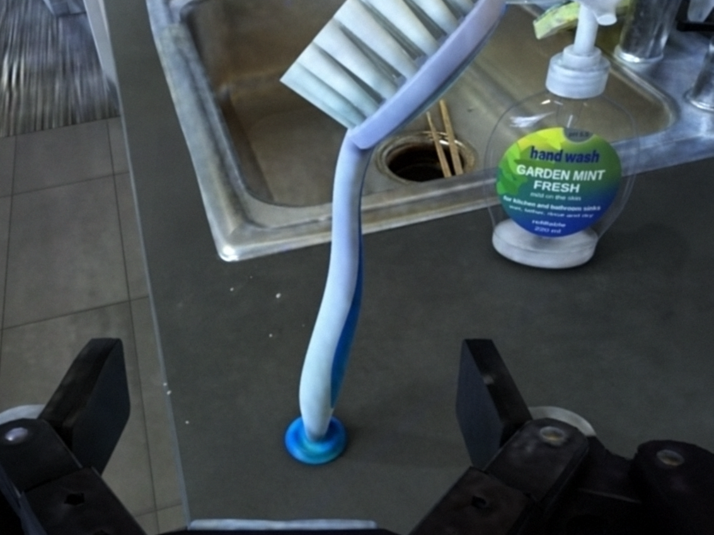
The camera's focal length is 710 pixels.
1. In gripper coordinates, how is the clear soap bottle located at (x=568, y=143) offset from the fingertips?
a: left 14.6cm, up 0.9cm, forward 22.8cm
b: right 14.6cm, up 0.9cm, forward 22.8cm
b: right 14.6cm, up 0.9cm, forward 22.8cm
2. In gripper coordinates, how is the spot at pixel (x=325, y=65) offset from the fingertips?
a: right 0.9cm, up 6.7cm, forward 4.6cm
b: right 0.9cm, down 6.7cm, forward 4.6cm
a: right 0.9cm, up 6.7cm, forward 4.6cm
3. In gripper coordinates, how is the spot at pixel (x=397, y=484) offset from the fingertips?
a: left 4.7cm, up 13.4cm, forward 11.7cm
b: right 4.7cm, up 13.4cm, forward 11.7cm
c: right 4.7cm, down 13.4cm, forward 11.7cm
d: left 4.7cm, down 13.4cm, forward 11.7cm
c: right 4.7cm, down 13.4cm, forward 11.7cm
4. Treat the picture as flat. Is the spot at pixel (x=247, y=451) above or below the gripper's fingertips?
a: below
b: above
a: below
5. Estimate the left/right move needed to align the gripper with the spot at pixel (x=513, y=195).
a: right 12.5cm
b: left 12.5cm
a: right 12.5cm
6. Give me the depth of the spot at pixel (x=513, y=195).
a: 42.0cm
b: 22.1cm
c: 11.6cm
a: 42.0cm
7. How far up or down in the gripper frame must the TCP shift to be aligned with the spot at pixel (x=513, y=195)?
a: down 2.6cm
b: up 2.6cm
a: down 2.6cm
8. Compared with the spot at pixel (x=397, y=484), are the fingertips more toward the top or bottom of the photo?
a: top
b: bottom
a: top
